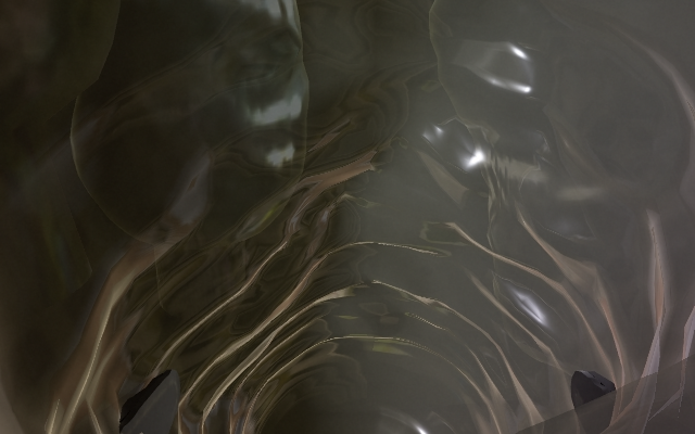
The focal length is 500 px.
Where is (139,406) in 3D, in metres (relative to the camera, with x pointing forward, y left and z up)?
(0.075, 0.031, -0.028)

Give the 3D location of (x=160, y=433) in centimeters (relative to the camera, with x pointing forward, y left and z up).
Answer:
(8.3, 3.1, -3.5)

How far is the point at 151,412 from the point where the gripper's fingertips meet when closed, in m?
0.04

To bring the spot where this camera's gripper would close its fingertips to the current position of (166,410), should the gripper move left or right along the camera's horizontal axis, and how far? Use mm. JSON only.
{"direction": "left", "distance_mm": 36}

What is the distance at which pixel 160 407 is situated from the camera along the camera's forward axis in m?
0.08

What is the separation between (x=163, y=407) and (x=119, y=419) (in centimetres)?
1.3

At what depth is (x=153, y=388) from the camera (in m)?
0.08

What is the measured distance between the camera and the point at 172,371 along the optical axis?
0.290 feet

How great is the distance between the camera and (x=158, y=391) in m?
0.08

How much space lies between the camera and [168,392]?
0.09 m

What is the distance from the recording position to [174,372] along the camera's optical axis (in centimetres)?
8.9

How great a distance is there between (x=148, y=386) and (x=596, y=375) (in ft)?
0.25

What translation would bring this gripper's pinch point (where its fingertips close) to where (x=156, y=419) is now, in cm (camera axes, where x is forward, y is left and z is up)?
(-1.4, 3.6, -0.3)

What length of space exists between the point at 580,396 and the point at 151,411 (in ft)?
0.24

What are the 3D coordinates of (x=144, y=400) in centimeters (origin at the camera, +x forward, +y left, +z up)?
(7.7, 3.1, -2.8)

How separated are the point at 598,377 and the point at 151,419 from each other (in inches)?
2.92

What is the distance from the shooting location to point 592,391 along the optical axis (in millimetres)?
84

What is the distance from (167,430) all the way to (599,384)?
0.240 ft

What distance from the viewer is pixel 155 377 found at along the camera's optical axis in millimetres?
86

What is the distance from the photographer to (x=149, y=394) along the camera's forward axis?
0.08 meters
